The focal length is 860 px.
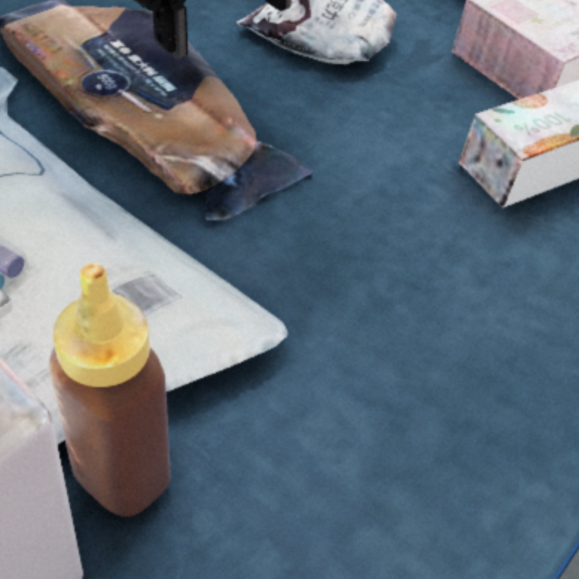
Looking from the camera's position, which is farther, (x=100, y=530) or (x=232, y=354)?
(x=232, y=354)

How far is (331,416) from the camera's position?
19.29 inches

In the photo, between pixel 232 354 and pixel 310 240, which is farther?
pixel 310 240

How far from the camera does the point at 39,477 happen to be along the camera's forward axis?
31.7 centimetres

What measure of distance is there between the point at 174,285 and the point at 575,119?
1.021 feet

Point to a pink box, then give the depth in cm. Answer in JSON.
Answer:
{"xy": [552, 46], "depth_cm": 66.0}

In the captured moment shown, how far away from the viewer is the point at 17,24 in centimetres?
66.5

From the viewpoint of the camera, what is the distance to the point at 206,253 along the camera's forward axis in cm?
56.1

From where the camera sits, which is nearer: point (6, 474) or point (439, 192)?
point (6, 474)

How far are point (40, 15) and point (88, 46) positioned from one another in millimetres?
63

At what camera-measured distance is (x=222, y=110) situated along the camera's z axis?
0.616 m

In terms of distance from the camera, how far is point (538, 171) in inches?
23.73

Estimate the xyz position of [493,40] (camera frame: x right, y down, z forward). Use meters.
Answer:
(0.162, -0.198, 0.692)

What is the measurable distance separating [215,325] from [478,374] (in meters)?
0.160

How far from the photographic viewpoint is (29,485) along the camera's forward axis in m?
0.315

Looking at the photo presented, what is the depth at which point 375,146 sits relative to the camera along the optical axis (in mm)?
645

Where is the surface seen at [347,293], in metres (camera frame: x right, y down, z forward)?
(0.037, 0.003, 0.550)

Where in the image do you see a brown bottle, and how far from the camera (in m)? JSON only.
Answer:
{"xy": [101, 448], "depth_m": 0.385}

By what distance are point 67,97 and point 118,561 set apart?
13.76 inches
